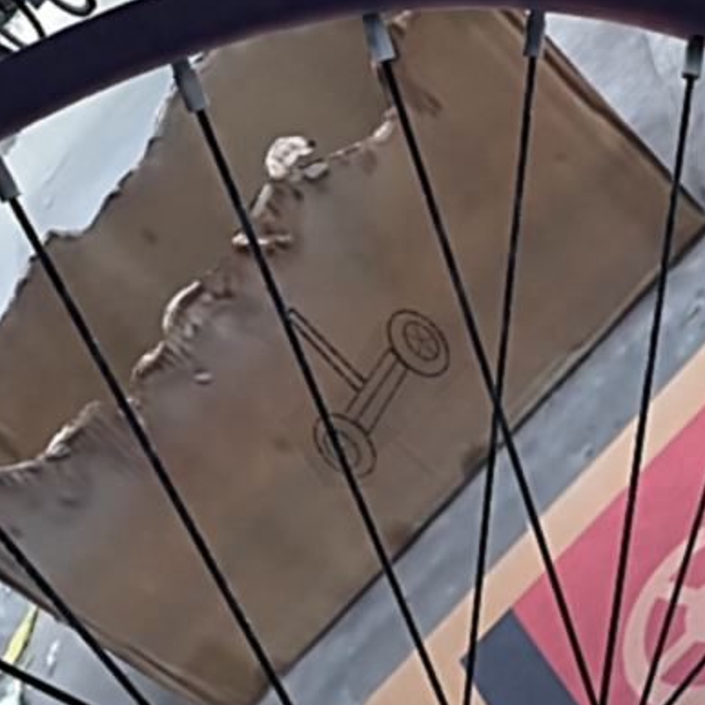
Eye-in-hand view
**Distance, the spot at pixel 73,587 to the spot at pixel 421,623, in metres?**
About 0.30 m

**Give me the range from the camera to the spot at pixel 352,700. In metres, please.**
About 1.17 m

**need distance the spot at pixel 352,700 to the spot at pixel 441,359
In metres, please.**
About 0.29 m

